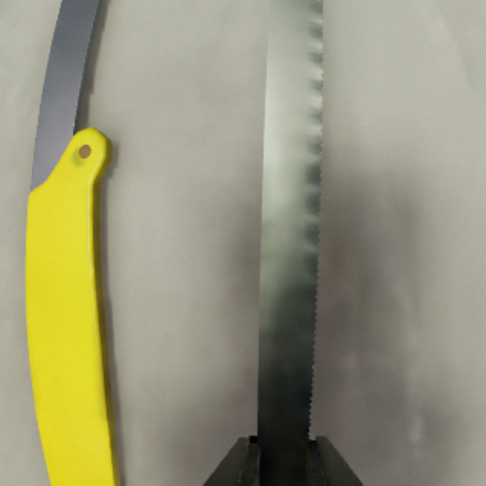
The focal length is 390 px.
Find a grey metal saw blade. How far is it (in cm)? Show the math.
Pixel: (299, 134)
Opposite edges: (260, 232), (319, 234)
Apparent size = √((319 - 260)² + (234 - 232)²) = 59 px
Actual size ≈ 1.2 cm
Depth = focal length × actual size / apparent size = 390 × 1.2 / 59 = 7.9 cm
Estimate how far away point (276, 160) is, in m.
0.076
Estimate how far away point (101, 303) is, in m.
0.108
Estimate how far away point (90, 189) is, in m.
0.104
